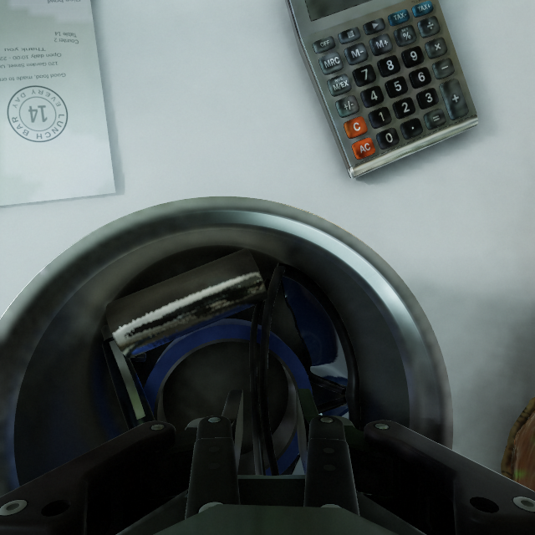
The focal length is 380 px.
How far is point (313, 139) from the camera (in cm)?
25.0
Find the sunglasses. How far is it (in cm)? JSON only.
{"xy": [315, 318], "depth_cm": 22.3}
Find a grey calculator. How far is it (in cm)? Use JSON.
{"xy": [364, 79], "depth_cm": 23.8}
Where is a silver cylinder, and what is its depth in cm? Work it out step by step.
Location: (153, 328)
Edges: (111, 334), (260, 273)
Apparent size = √((260 − 111)² + (334 − 273)²) = 161 px
Physical size ≈ 8.1 cm
Depth = focal length × physical size / apparent size = 380 × 8.1 / 161 = 19.1 cm
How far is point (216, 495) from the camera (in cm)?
8.5
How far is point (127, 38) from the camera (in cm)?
23.2
